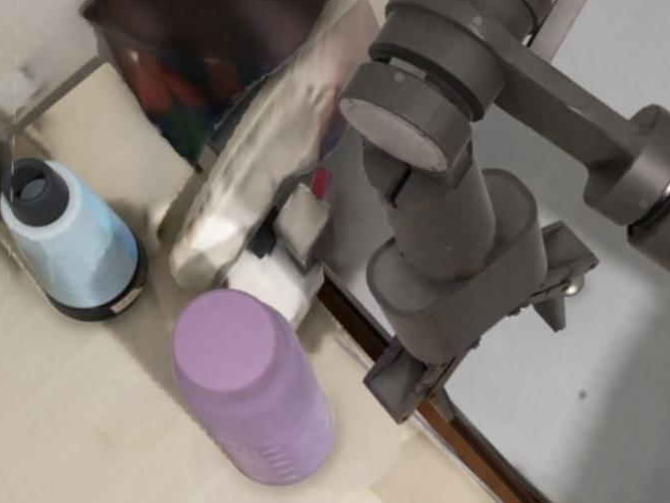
1. what is distance of the light blue thread cone at [53, 238] to the camera
The light blue thread cone at [53, 238] is at a depth of 1.038 m.
2. Find the distance between the spot at pixel [661, 216] and the camera.
The spot at pixel [661, 216] sits 0.753 m from the camera.
3. The spot at pixel [213, 57] is how far from the camera?
From the lens, the spot at pixel [213, 57] is about 1.171 m away.
4. How far does the camera sit from the spot at pixel [93, 274]?
The spot at pixel [93, 274] lies at roughly 1.100 m from the camera.
5. How far does the camera sit from the spot at pixel [103, 415]?
From the lens, the spot at pixel [103, 415] is about 1.150 m away.
6. How far off is the spot at pixel [271, 125] from whoever took this picture?
The distance from the camera to the spot at pixel [271, 125] comes out to 1.145 m.
